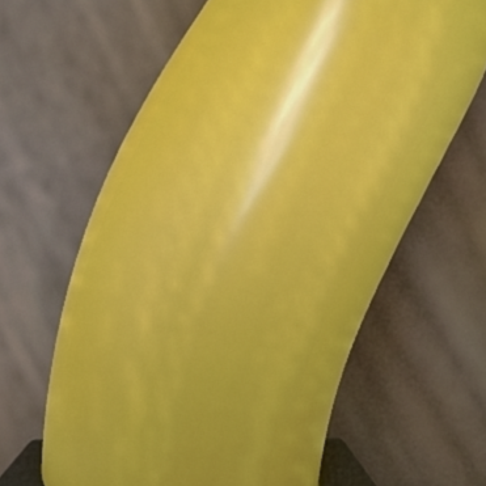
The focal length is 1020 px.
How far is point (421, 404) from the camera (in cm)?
15.4
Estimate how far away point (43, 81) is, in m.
0.146
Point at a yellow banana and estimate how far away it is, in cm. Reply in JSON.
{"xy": [191, 336], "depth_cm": 10.7}
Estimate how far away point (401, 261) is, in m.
0.150
